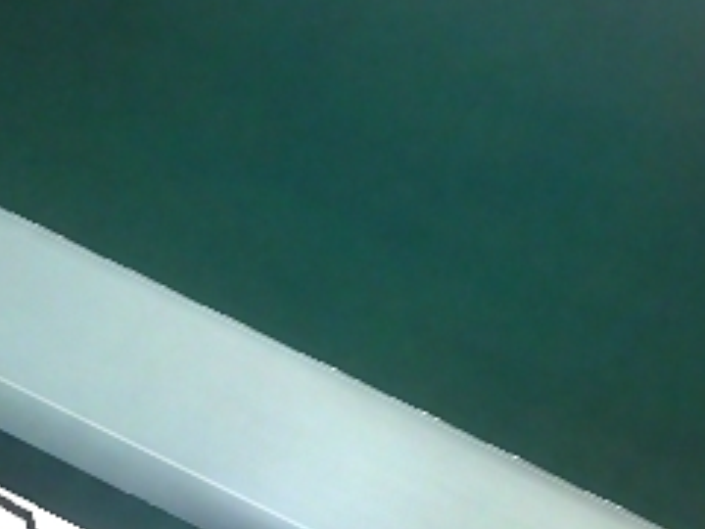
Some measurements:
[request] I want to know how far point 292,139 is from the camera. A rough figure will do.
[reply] approximately 34 centimeters
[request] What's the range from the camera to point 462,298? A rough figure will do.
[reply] approximately 34 centimeters
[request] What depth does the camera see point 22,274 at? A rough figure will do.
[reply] approximately 32 centimeters
